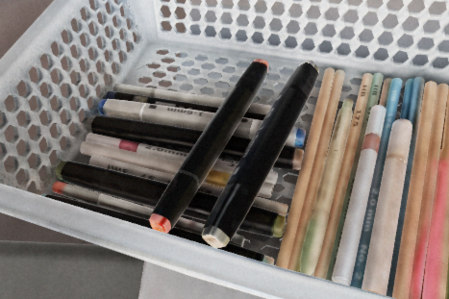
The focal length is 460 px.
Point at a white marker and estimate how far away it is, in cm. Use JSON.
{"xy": [362, 190], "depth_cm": 26.5}
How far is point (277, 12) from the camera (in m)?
0.412
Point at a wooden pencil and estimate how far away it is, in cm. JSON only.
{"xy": [326, 83], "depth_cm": 33.6}
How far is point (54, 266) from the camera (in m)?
0.531
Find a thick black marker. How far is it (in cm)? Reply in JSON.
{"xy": [276, 129], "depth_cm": 27.8}
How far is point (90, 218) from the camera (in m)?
0.202
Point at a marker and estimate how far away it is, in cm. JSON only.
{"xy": [393, 178], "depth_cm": 26.4}
